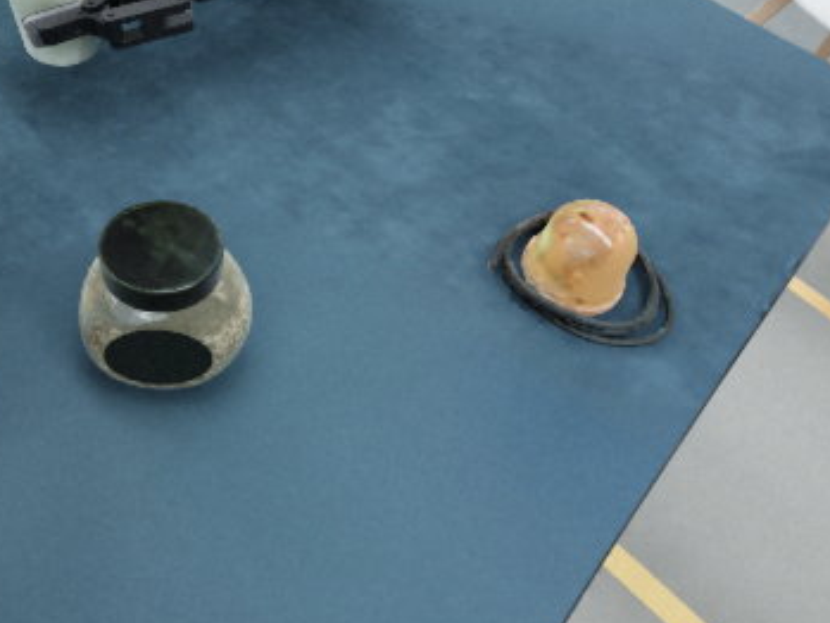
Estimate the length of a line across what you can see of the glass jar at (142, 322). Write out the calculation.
Actual span ~ 9.2 cm
Edge pixels: (81, 326), (252, 316)
Apparent span = sqrt((252 - 81)**2 + (326 - 316)**2) = 171 px
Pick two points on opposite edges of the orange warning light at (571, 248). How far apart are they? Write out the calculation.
Actual span ~ 6.6 cm
Edge pixels: (539, 233), (625, 275)
Apparent span = sqrt((625 - 539)**2 + (275 - 233)**2) = 96 px
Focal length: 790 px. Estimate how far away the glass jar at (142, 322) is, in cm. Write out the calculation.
Distance from the camera = focal length * actual span / apparent span = 790 * 9.2 / 171 = 42.5 cm
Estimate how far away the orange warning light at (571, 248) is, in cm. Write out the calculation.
Distance from the camera = focal length * actual span / apparent span = 790 * 6.6 / 96 = 54.3 cm
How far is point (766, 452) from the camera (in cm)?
142.8
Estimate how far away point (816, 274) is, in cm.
173.9
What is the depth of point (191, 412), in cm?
47.0
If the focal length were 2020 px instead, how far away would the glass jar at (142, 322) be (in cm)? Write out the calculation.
Distance from the camera = focal length * actual span / apparent span = 2020 * 9.2 / 171 = 108.7 cm
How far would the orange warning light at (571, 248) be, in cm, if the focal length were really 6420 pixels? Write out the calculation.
Distance from the camera = focal length * actual span / apparent span = 6420 * 6.6 / 96 = 441.4 cm
